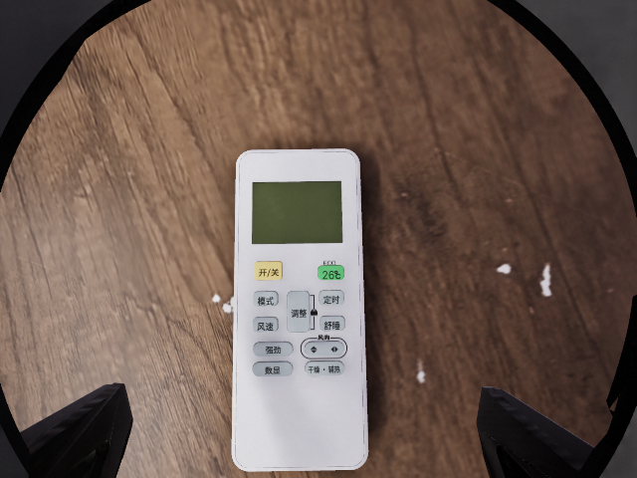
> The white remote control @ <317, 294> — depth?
Around 15.4 cm.
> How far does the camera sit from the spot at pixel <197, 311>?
Around 17.0 cm.
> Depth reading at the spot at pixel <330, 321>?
Around 15.1 cm.
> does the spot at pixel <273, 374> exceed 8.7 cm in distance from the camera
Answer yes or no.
Yes.
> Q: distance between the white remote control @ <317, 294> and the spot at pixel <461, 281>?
Around 6.8 cm.
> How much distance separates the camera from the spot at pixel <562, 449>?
Around 6.9 cm.
